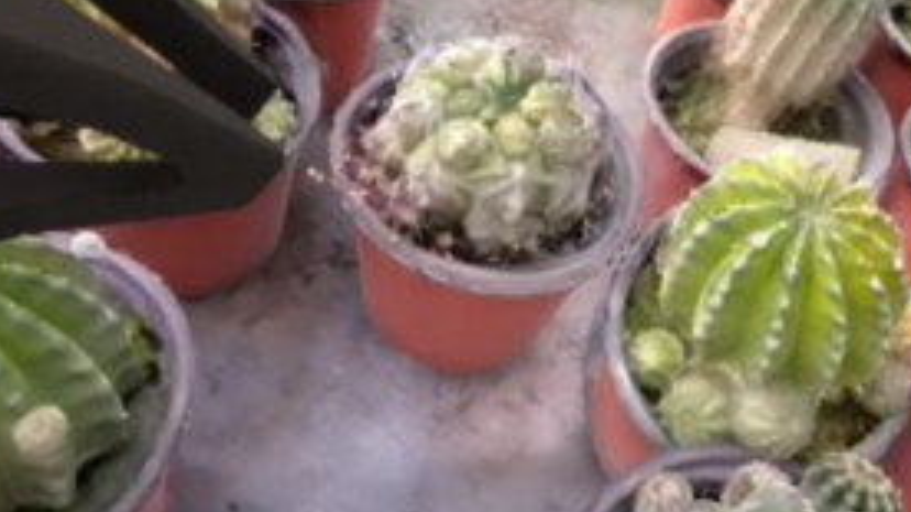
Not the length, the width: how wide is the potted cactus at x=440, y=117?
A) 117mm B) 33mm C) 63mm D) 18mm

A)

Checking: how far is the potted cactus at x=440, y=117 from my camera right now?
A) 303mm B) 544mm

A)

